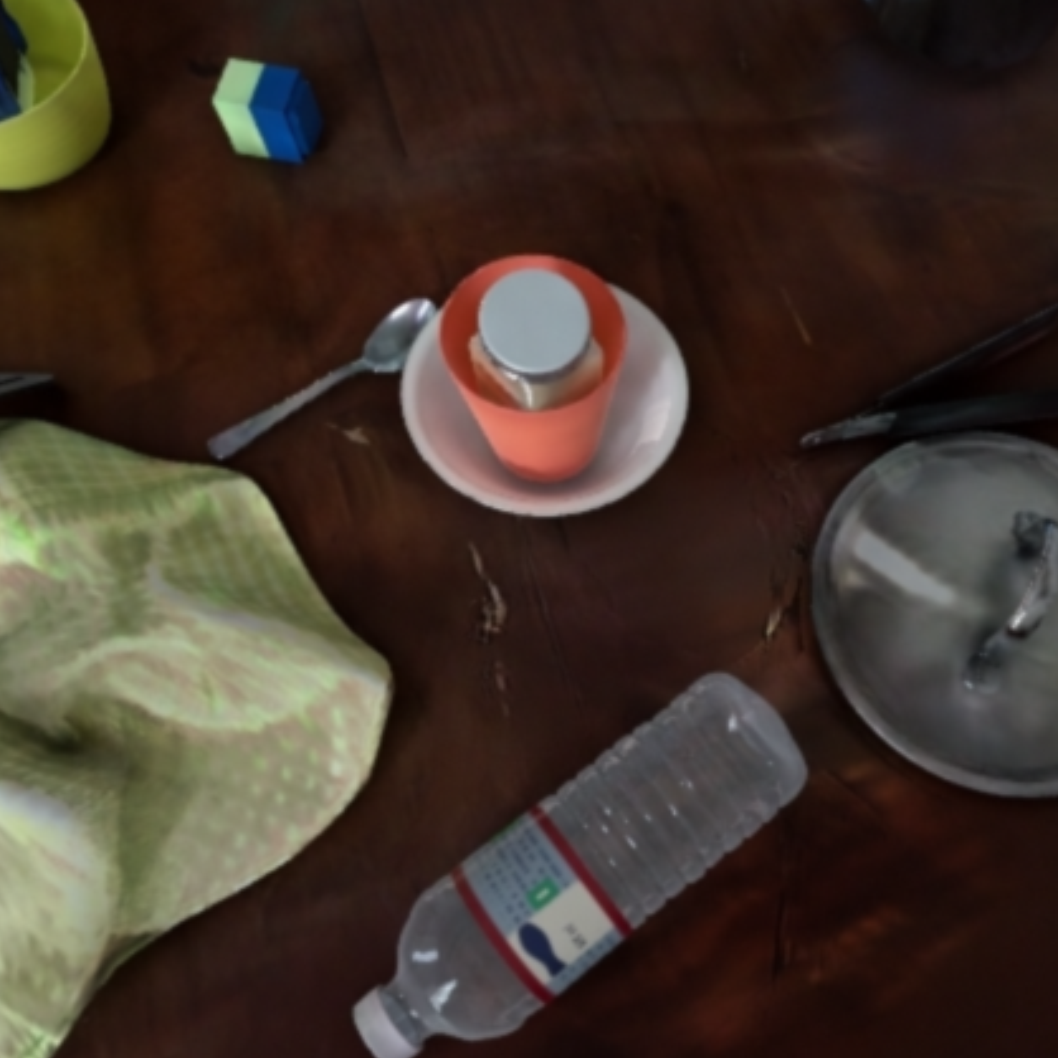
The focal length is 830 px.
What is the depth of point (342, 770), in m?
0.36
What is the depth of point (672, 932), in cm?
36.2
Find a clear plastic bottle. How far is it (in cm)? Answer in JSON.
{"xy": [661, 818], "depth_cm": 31.2}
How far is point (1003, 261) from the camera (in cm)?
48.6
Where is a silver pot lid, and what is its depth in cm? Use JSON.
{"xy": [965, 631], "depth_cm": 40.1}
